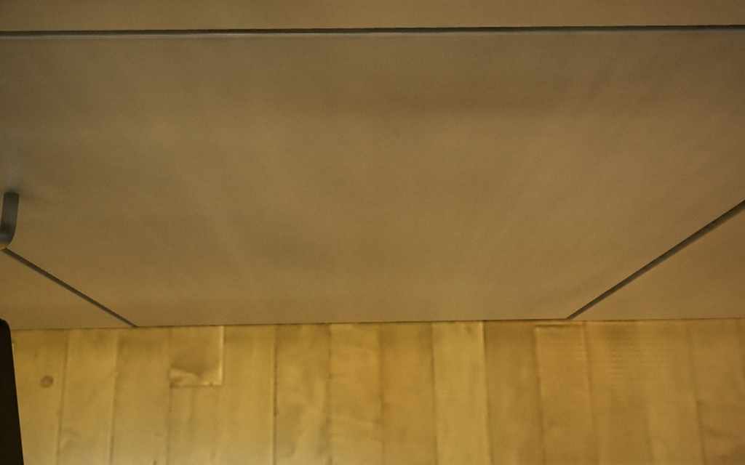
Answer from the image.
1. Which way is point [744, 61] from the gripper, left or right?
I'd say right.
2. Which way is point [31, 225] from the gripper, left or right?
I'd say left.
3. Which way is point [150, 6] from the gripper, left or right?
I'd say left.
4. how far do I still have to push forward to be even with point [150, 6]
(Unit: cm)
Point [150, 6]: 15.0 cm.
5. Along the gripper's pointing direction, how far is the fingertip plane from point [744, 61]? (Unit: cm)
Still 18.9 cm.
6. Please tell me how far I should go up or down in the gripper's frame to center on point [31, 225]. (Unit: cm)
It's 5.2 cm down.
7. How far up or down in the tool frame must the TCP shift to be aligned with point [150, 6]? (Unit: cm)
The gripper should go 5.4 cm up.
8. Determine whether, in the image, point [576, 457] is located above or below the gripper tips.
Point [576, 457] appears below the gripper tips in the image.
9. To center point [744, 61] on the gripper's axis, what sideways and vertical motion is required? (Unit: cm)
Shift 12.8 cm right and 3.9 cm up.
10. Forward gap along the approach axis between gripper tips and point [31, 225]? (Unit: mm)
Approximately 347 mm.
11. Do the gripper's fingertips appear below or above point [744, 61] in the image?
The gripper's fingertips appear below point [744, 61] in the image.
